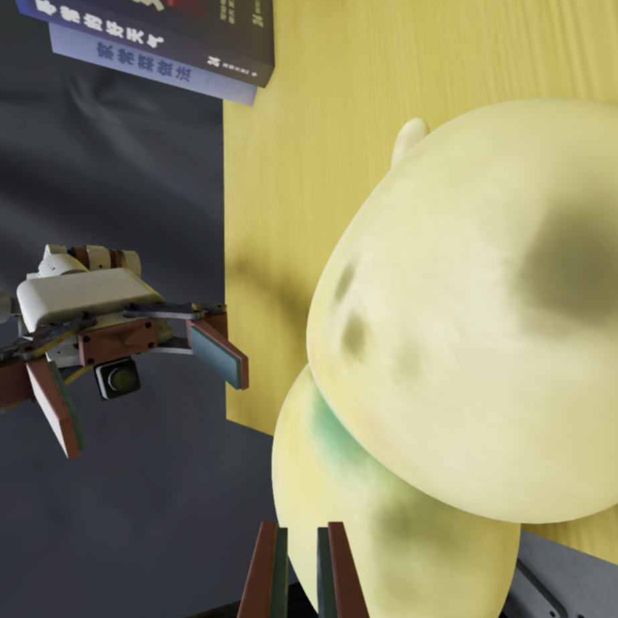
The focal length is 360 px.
Q: i need the depth for the surface at (295, 441)
A: That's 16 cm.
Q: Tell me the distance from the viewpoint to the surface at (568, 409).
A: It's about 8 cm away.
Q: Range to the surface at (598, 343)?
A: About 8 cm from the camera.
Q: 48 cm: is the surface at (53, 312) farther than that from the camera?
A: no
Q: What's the depth of the surface at (504, 223) in this frame?
A: Somewhere near 9 cm.
Q: Could you work out the distance between the surface at (458, 450) and the surface at (568, 409)?
A: I'd say 3 cm.
Q: How far does the surface at (295, 441) sit from the surface at (53, 312)?
A: Close to 18 cm.
